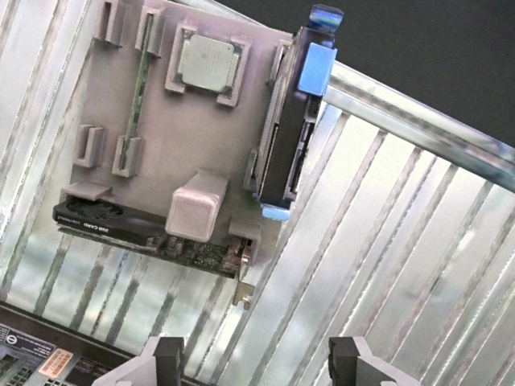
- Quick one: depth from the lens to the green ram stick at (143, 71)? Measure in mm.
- Depth: 352 mm.
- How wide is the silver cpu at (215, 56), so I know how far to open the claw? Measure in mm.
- About 53 mm.
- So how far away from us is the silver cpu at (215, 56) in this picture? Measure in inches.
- Maybe 13.9 in.
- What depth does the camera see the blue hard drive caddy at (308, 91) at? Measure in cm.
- About 22.3 cm.
